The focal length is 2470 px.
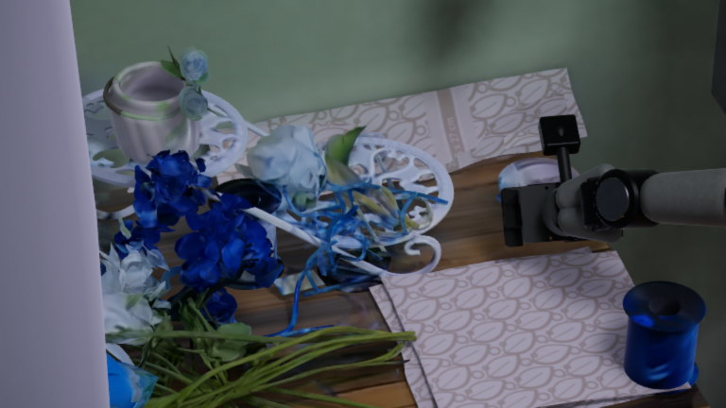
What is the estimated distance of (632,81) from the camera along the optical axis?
314.0 centimetres

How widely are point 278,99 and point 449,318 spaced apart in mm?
409

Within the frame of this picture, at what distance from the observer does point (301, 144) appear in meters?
2.834

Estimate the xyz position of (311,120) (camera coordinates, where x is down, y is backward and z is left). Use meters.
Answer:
(-0.103, -3.026, 0.063)

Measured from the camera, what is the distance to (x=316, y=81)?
3.011 meters

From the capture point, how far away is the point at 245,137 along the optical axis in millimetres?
2776

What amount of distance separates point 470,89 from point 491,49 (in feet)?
0.182

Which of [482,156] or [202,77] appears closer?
[202,77]

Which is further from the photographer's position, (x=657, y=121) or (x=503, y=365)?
(x=657, y=121)

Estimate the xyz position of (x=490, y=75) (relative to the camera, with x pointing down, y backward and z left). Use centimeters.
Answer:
(-16.1, -307.5, -15.8)

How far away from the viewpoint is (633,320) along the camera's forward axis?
8.593 ft

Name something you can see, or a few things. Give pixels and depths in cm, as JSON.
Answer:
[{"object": "blue spool", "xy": [658, 354], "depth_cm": 263.1}, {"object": "white pot", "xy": [146, 92], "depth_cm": 275.5}, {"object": "pale blue flower", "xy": [284, 159], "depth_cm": 282.5}, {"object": "white ornate metal plant stand", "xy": [365, 144], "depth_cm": 296.0}]

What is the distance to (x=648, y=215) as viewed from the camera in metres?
2.604

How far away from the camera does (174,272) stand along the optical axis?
2.739 m

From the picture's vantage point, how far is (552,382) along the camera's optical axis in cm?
266.5

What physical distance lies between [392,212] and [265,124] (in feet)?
0.846

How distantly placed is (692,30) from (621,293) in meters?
0.469

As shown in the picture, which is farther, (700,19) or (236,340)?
(700,19)
